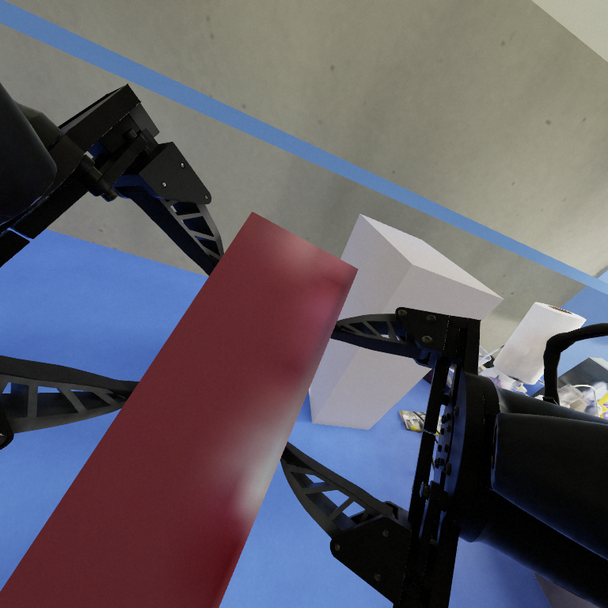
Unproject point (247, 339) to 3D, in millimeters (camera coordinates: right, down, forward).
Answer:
(-35, 22, 139)

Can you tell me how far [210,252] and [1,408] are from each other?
108mm

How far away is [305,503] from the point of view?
0.12 meters

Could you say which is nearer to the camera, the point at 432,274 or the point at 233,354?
the point at 233,354

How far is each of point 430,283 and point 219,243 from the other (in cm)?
19.7

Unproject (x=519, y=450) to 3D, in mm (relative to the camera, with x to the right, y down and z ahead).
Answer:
(62, 42, 65)

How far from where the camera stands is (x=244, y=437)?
127 mm

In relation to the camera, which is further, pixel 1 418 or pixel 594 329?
pixel 594 329

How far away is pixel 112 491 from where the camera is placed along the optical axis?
0.11m

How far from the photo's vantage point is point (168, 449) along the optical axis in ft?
0.39

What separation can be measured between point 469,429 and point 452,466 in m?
0.02

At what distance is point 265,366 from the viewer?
13.8 centimetres

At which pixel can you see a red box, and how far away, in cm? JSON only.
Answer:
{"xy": [219, 365], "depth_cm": 13.2}

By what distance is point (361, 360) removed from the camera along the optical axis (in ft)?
0.94

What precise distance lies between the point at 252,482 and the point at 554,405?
15.4 centimetres

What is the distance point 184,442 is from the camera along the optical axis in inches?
4.71

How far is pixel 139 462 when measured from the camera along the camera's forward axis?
0.11 meters

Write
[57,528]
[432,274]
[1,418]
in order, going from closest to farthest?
[1,418] → [57,528] → [432,274]
